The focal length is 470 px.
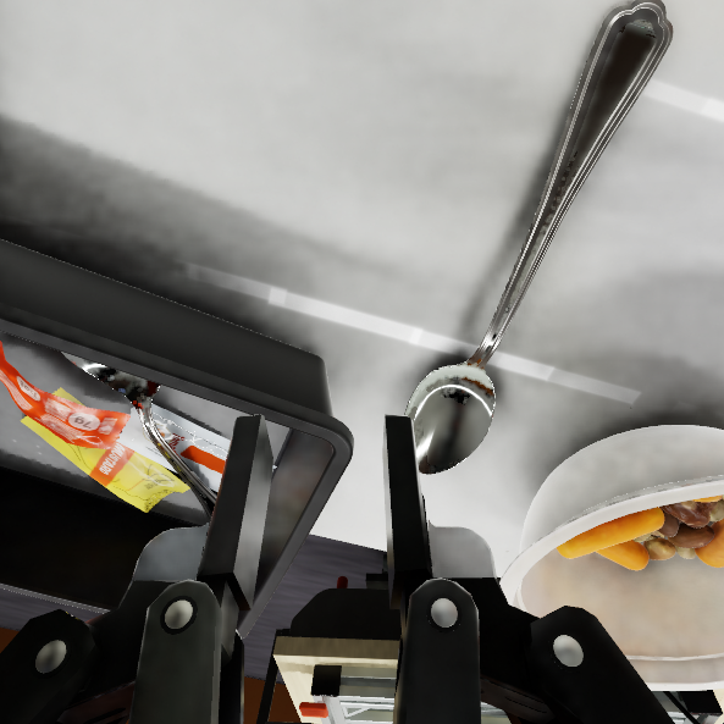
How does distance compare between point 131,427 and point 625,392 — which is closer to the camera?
point 625,392

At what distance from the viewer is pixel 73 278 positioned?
0.545ft

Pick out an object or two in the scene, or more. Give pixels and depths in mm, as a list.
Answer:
- red packet (34, 399): 186 mm
- metal spoon (612, 82): 126 mm

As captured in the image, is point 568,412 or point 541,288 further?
point 568,412

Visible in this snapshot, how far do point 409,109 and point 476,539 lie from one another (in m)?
0.119

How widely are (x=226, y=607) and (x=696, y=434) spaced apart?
17.8 centimetres

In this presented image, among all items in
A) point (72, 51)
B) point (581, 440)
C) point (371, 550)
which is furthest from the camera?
point (371, 550)

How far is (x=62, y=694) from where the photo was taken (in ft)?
0.228

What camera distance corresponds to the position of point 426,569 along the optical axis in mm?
84

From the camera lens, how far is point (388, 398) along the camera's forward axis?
0.204 meters

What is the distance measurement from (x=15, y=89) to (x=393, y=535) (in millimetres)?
171

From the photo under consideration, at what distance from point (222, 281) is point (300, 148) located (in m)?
0.058

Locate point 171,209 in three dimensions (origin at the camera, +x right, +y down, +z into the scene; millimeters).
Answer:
(-66, -53, 160)

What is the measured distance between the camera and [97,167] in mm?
154

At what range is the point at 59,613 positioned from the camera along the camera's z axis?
0.252ft

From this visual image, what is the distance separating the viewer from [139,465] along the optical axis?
0.233 m

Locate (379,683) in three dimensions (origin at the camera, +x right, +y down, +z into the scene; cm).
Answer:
(2.3, 42.7, 62.7)

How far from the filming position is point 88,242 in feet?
0.558
